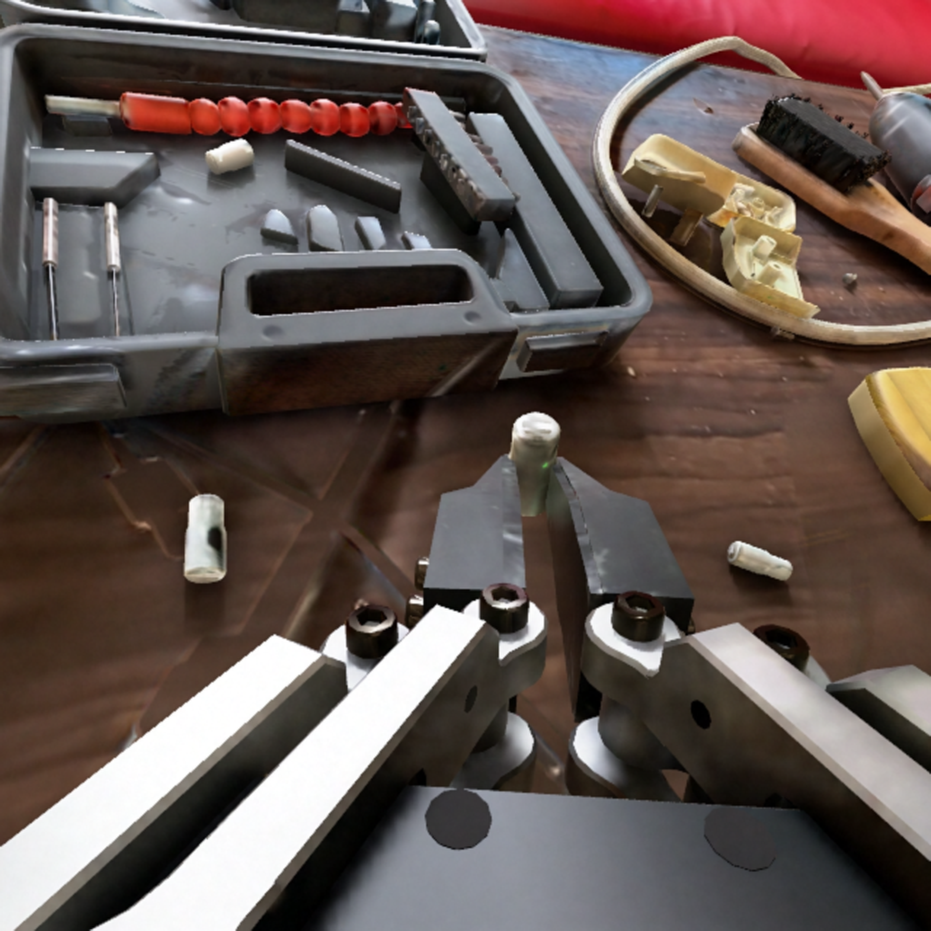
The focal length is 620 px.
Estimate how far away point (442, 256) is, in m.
0.212
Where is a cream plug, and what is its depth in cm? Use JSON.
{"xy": [659, 165], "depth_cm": 28.1}
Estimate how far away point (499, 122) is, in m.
0.288
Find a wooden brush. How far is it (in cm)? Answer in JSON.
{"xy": [805, 169], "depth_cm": 35.3}
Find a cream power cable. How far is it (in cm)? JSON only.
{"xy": [856, 338], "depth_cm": 28.7}
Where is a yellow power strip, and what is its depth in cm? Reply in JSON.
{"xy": [911, 453], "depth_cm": 23.8}
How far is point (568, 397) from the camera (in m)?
0.233
